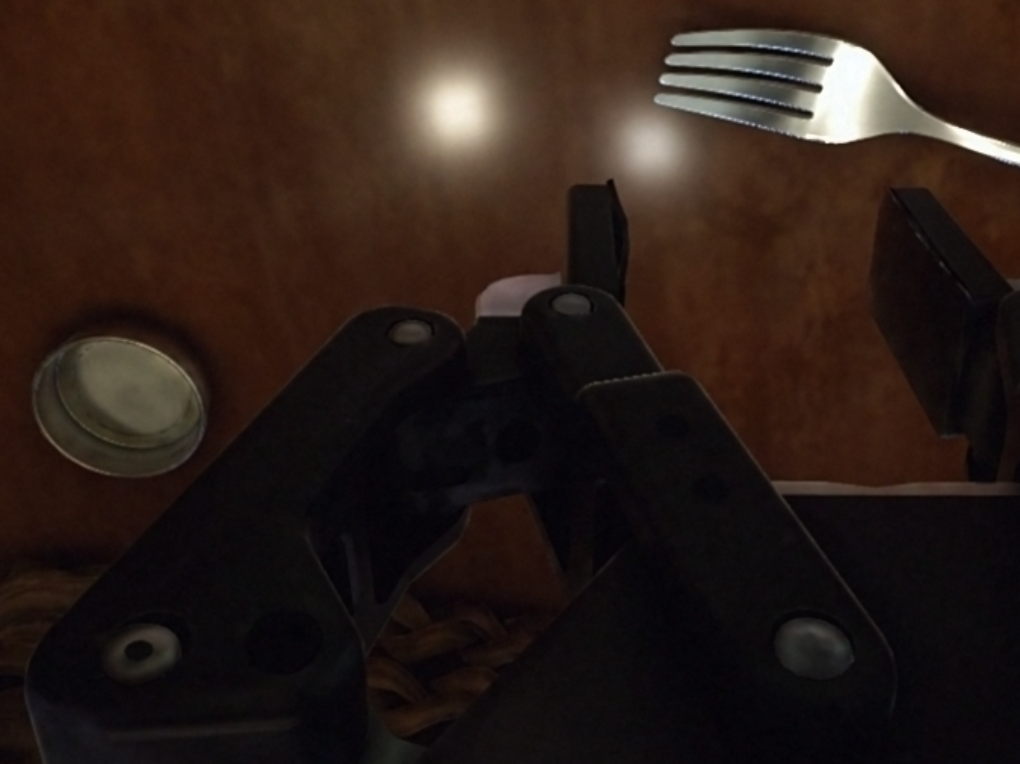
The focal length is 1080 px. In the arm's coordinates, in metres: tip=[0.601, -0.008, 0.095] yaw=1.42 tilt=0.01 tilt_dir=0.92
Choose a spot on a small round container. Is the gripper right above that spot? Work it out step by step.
Small round container: at (154, 387)
Where the gripper would land: (676, 72)
Gap right in the image ≈ -0.133 m
Gap up in the image ≈ -0.085 m
Image right, in the arm's axes = (cos(yaw), sin(yaw)) = (cos(1.42), sin(1.42)) = (0.150, 0.989)
Image up, in the arm's axes = (-sin(yaw), cos(yaw)) = (-0.989, 0.150)
Move = gap right * image right + gap up * image up = -0.133 * (0.150, 0.989) + (-0.085) * (-0.989, 0.150) = (0.064, -0.144) m
Target = tip + move = (0.601, -0.008) + (0.064, -0.144) = (0.665, -0.152) m
Length of the move = sqrt(0.064^2 + (-0.144)^2) = 0.158 m
Lined up (within 0.02 m)? 0.158 >= 0.02, so no
